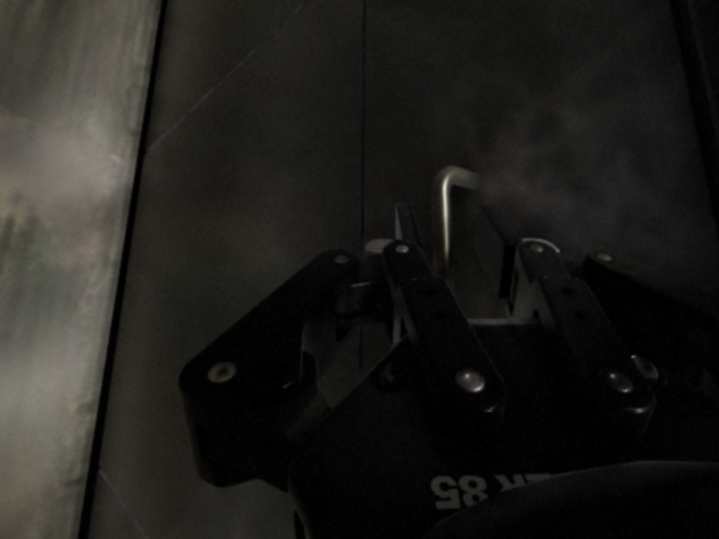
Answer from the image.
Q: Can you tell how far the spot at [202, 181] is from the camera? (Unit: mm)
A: Depth: 470 mm.
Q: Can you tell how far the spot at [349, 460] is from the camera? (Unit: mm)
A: Depth: 71 mm.
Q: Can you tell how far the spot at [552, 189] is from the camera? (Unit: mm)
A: Depth: 155 mm.
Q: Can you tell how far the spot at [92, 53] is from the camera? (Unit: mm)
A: Depth: 667 mm.
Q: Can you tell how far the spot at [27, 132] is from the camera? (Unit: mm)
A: Depth: 622 mm.
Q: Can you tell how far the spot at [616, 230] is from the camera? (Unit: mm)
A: Depth: 138 mm.
